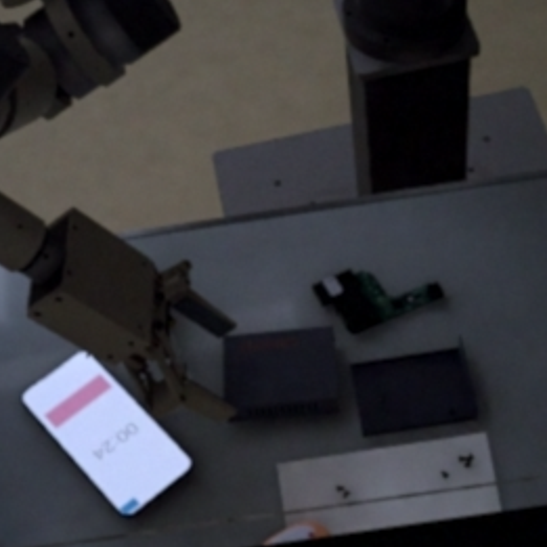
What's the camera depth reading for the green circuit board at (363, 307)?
By my estimate, the green circuit board at (363, 307) is 988 millimeters from the camera.
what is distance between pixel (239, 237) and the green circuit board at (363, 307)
Pixel (239, 237) and the green circuit board at (363, 307) sit about 149 millimeters from each other.
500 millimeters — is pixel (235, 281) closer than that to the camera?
No.
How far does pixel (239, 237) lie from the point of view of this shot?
Looking through the camera, pixel (239, 237) is about 1066 millimeters away.
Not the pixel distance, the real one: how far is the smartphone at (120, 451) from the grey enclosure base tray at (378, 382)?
The straight-line distance between the smartphone at (120, 451) and the grey enclosure base tray at (378, 382) is 224 millimeters.
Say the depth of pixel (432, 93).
By my estimate, pixel (432, 93) is 1269 millimeters from the camera.
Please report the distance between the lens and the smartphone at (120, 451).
The smartphone at (120, 451) sits 928 millimeters from the camera.
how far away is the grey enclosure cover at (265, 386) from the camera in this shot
By my estimate, the grey enclosure cover at (265, 386) is 931 millimeters from the camera.
